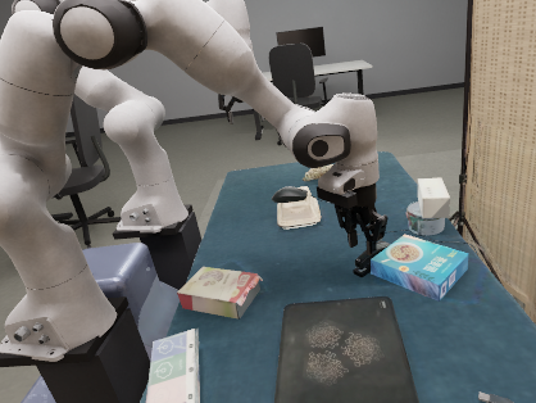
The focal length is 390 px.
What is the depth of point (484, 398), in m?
0.59
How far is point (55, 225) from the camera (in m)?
0.71
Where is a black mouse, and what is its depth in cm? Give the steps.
Position in the image: (300, 193)
Opposite edges: (274, 194), (307, 194)
Apparent span = 307 − 274 = 33 px
Real span ≈ 9.9 cm
Depth = focal length × real span / apparent span = 390 × 9.9 / 33 = 117.0 cm
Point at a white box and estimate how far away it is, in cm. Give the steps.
Position in the image: (431, 193)
Opposite edges: (418, 198), (450, 198)
Apparent span = 450 − 418 = 32 px
Real span ≈ 8.2 cm
Depth = focal length × real span / apparent span = 390 × 8.2 / 32 = 99.9 cm
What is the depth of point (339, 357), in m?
0.70
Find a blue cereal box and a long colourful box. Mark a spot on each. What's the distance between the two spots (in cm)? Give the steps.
Blue cereal box: pixel (434, 267), depth ≈ 83.9 cm
Long colourful box: pixel (173, 367), depth ≈ 66.1 cm
Difference across the image ≈ 51.3 cm
Depth difference = 83.9 − 66.1 = 17.8 cm
Total distance = √(difference across the image² + depth difference²) = √(51.3² + 17.8²) = 54.3 cm
